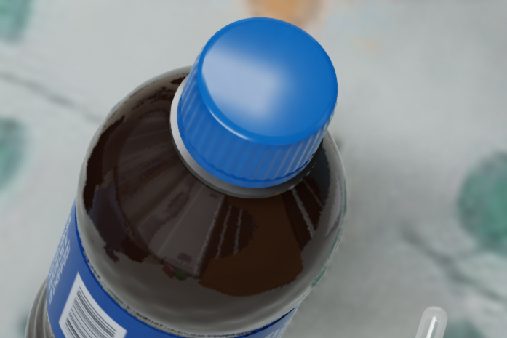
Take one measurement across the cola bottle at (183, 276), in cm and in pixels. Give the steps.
Real size ≈ 5.4 cm
Opposite edges: (66, 221), (287, 325)
Size in pixels = sqrt((287 - 66)^2 + (325 - 221)^2) = 244 px
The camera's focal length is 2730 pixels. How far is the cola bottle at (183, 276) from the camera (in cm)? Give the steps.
Depth = focal length * real size / size in pixels = 2730 * 5.4 / 244 = 60.4 cm
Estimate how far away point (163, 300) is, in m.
0.575
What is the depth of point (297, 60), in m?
0.543
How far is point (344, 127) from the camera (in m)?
0.727
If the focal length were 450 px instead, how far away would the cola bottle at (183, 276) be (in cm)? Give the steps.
Depth = focal length * real size / size in pixels = 450 * 5.4 / 244 = 10.0 cm
